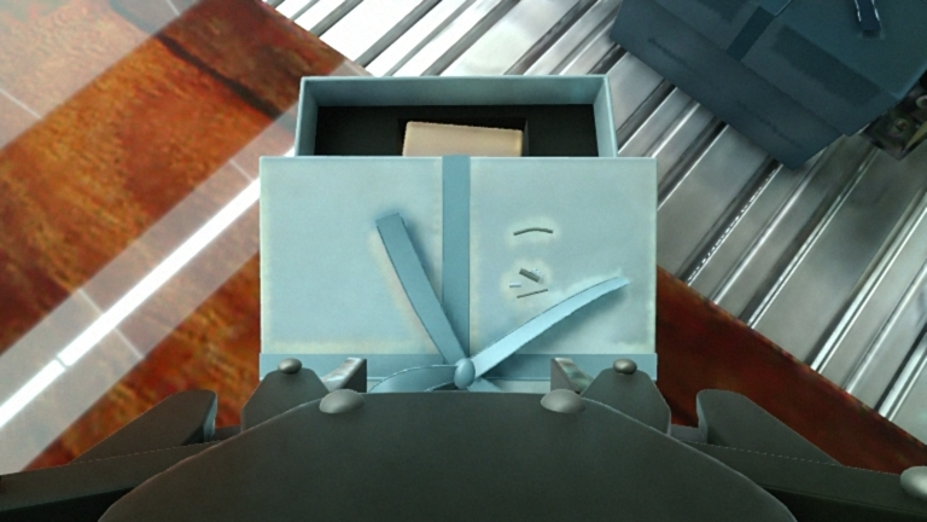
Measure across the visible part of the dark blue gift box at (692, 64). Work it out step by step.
Physical size ≈ 14.3 cm
Edges: (618, 12), (818, 152)
Size in the image = √((818 - 618)² + (152 - 12)²) = 244 px
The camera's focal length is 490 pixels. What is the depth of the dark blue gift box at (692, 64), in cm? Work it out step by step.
Distance = focal length × physical size / size in the image = 490 × 14.3 / 244 = 28.7 cm
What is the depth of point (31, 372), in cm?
26.0
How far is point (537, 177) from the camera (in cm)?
18.2
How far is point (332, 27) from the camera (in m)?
0.330
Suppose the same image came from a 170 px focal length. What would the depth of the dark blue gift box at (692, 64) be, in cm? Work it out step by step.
Distance = focal length × physical size / size in the image = 170 × 14.3 / 244 = 10.0 cm
